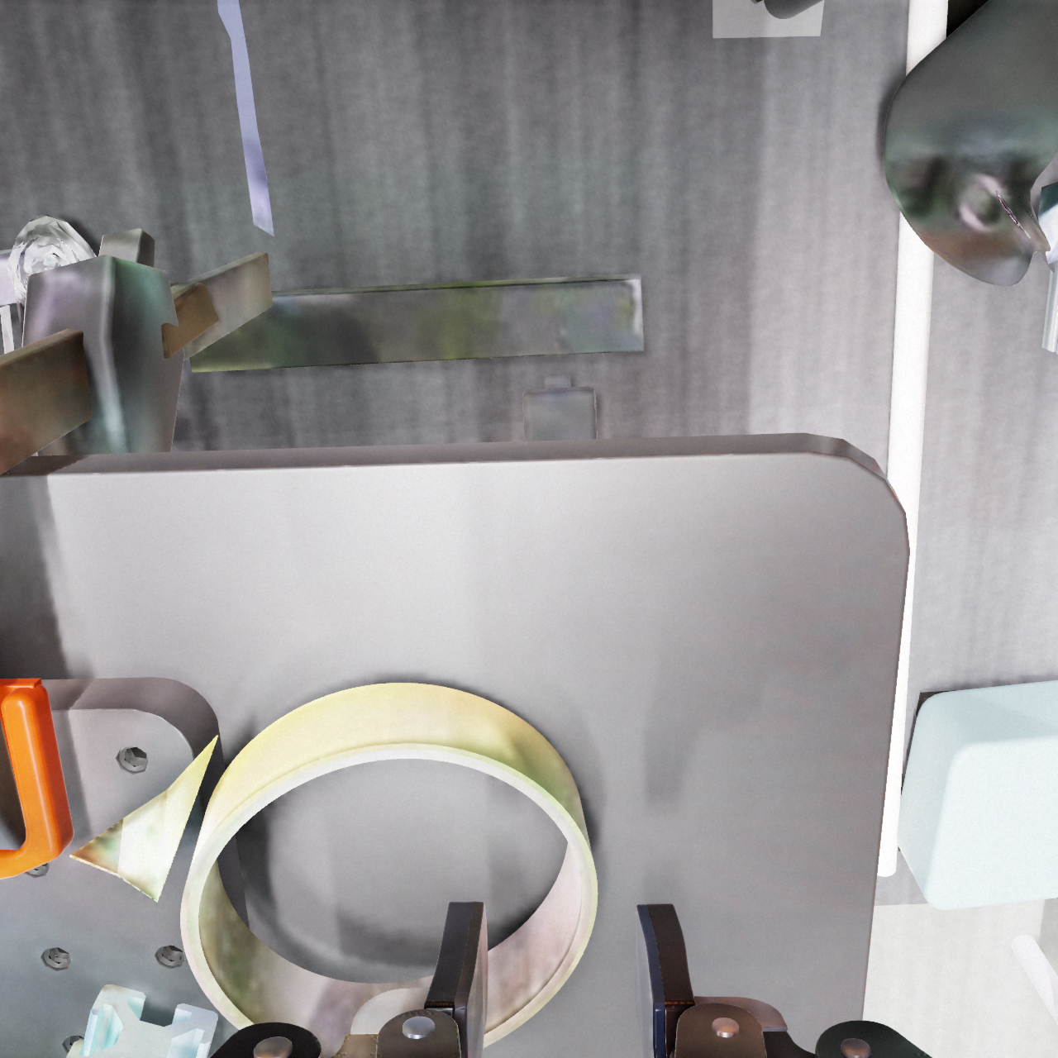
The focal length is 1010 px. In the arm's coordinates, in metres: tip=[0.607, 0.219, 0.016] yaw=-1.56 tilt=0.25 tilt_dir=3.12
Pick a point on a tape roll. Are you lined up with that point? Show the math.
Tape roll: pixel (364, 726)
Spot straight below the gripper: (557, 826)
Offset right in the picture ~ -0.038 m
Offset up in the picture ~ 0.039 m
Picture right, in the arm's axes = (cos(yaw), sin(yaw)) = (cos(-1.56), sin(-1.56)) = (0.011, -1.000)
Picture up, in the arm's axes = (-sin(yaw), cos(yaw)) = (1.000, 0.011)
Move = offset right * picture right + offset up * picture up = -0.038 * (0.011, -1.000) + 0.039 * (1.000, 0.011) = (0.039, 0.038) m
New position = tip + move = (0.607, 0.219) + (0.039, 0.038) = (0.646, 0.257) m
Length of the move = sqrt(0.039**2 + 0.038**2) = 0.054 m
Lined up (within 0.02 m)? 0.054 >= 0.02, so no
